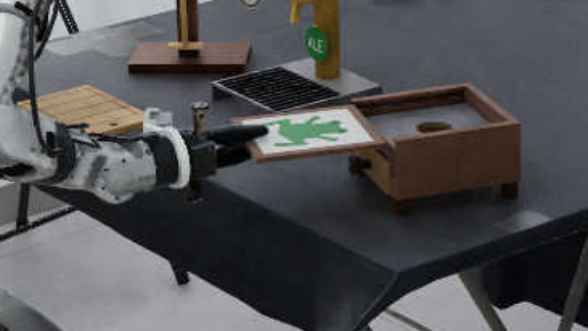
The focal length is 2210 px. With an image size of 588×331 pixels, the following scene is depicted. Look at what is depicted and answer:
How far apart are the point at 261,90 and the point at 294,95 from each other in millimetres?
66

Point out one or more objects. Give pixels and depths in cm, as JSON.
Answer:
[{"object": "beer tap", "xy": [320, 79], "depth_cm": 272.1}, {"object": "wooden box", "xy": [471, 143], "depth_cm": 236.7}, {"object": "green frog panel", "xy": [283, 138], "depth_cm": 236.6}]

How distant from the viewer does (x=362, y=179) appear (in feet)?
8.129

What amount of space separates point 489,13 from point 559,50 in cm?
18.5

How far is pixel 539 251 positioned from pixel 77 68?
3.216ft

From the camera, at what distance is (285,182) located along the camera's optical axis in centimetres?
247.6

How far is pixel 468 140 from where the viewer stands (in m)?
2.364

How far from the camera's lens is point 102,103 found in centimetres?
271.6

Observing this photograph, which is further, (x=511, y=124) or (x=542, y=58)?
(x=542, y=58)

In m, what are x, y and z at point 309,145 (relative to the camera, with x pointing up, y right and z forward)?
(0.021, 0.016, 2.345)

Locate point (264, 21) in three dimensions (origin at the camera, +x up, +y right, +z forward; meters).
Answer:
(0.197, -0.041, 3.030)

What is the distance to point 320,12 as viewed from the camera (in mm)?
2689

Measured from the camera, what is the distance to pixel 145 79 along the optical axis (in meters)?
2.819

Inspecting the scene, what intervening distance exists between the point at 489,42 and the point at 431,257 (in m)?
0.706

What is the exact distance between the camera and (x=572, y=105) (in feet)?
8.799

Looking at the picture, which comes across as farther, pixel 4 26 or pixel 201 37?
pixel 201 37

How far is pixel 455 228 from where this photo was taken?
92.03 inches

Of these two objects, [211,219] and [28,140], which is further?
[211,219]
